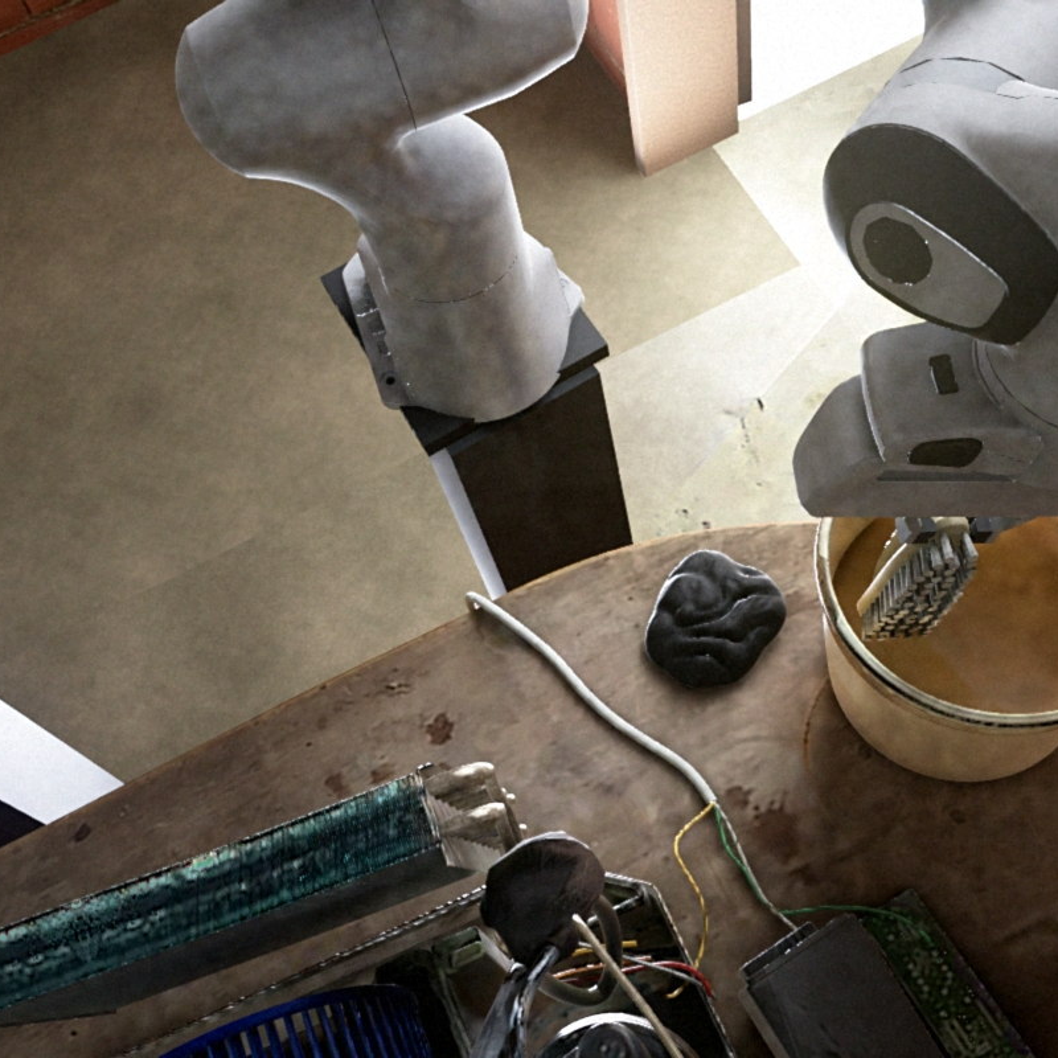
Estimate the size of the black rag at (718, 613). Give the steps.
Physical span ≈ 9.8 cm
Opposite edges: (683, 684), (743, 566)
Apparent span = √((743 − 683)² + (684 − 566)²) = 132 px
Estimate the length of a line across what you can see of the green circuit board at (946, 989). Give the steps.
Physical span ≈ 4.2 cm
Opposite edges: (918, 1010), (971, 971)
Apparent span = √((971 − 918)² + (1010 − 971)²) = 66 px
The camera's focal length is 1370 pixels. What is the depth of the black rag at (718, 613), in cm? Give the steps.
Depth = focal length × physical span ÷ apparent span = 1370 × 9.8 ÷ 132 = 101.7 cm
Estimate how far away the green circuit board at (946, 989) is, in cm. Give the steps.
Depth = focal length × physical span ÷ apparent span = 1370 × 4.2 ÷ 66 = 87.2 cm
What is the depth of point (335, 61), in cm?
78.4
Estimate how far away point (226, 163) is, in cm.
82.6
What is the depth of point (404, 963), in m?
0.77
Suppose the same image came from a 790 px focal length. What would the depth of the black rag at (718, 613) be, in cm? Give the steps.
Depth = focal length × physical span ÷ apparent span = 790 × 9.8 ÷ 132 = 58.7 cm
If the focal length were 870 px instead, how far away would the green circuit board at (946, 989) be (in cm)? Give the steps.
Depth = focal length × physical span ÷ apparent span = 870 × 4.2 ÷ 66 = 55.4 cm
